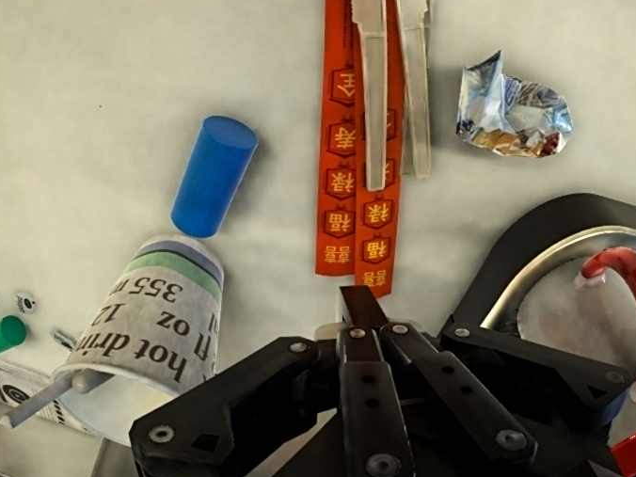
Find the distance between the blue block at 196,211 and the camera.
21.3 centimetres
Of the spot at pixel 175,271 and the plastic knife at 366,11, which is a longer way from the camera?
the spot at pixel 175,271
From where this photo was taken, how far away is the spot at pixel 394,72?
19.1 centimetres
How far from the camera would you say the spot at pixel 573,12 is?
17.1 centimetres
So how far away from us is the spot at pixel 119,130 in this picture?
21.6 centimetres
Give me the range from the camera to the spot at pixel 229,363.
34.5 centimetres
